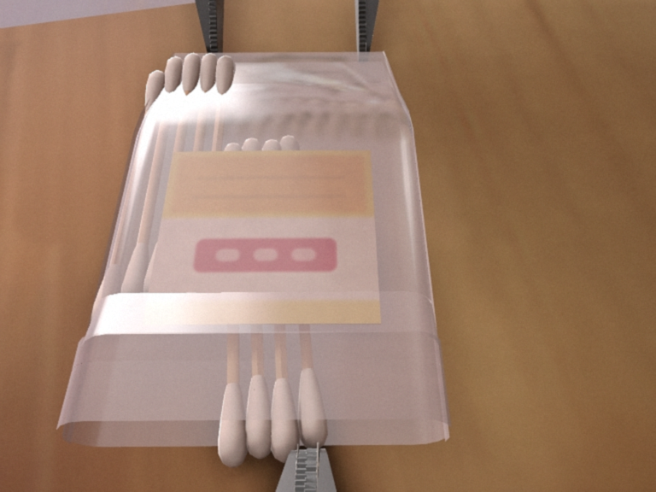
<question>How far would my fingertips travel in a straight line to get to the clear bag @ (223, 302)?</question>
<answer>I'd put it at 27 millimetres.</answer>
